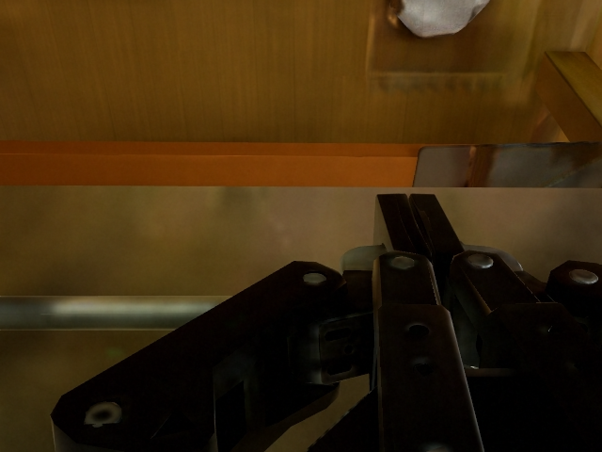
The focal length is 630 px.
What depth would a depth sensor at the camera report for the spot at pixel (91, 200)?
233 mm

How far apart, point to point, are the spot at pixel (468, 13) and the spot at pixel (91, 200)?
739 mm

Depth check: which is nearer the camera, the spot at pixel (505, 164) or the spot at pixel (460, 229)?
the spot at pixel (460, 229)

Give me the depth of the spot at pixel (353, 54).
924 mm

